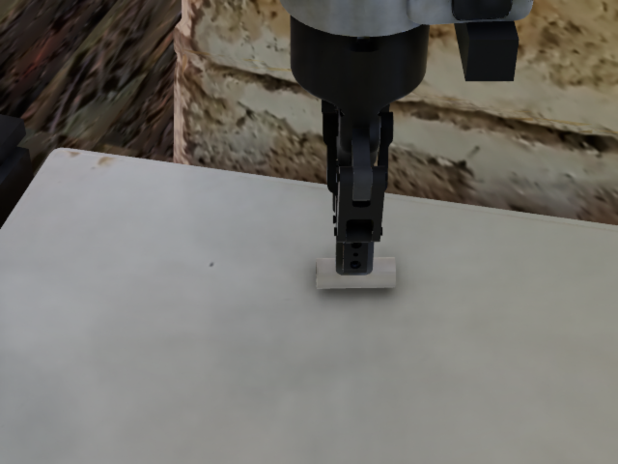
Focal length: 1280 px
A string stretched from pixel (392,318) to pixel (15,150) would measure 319 millimetres.
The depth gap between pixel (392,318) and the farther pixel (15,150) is 133 millimetres.
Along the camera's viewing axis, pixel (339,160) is 720 millimetres out.
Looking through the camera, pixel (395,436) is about 730 millimetres away.
